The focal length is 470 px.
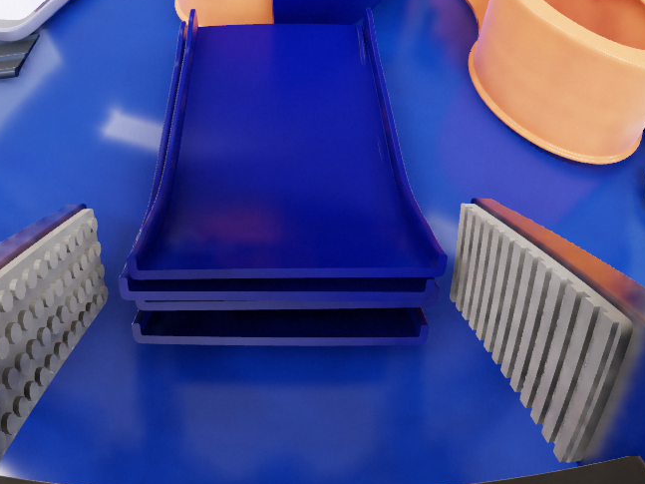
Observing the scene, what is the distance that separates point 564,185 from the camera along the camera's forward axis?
153mm

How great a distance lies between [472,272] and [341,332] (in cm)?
3.0

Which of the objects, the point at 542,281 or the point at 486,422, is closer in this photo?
the point at 542,281

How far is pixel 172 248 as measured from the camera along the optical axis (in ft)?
0.32

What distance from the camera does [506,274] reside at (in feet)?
0.25

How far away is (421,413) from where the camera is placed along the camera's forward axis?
0.367 feet

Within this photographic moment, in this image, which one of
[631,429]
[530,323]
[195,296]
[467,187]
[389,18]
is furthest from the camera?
[389,18]

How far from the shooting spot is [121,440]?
0.10 meters

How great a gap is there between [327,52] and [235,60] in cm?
3.1

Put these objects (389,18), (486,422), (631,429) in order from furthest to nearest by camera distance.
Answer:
(389,18), (486,422), (631,429)

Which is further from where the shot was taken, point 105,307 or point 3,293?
point 105,307

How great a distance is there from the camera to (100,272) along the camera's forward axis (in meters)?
0.09

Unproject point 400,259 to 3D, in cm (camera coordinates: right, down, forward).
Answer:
(1.6, 0.4, 9.5)

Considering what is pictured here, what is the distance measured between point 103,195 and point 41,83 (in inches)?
2.87

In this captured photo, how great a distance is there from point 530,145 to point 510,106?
16mm

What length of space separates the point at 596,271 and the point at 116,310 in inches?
4.46

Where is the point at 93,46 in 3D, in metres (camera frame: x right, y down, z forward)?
(-0.095, -0.086, 0.172)

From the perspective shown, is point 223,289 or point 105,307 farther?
point 105,307

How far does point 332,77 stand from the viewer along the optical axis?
0.14 m

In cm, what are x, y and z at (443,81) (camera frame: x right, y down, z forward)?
(4.7, -6.3, 17.2)

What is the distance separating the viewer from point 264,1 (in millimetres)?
158

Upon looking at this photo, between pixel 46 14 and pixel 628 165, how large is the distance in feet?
0.86

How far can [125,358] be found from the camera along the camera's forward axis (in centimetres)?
11.2
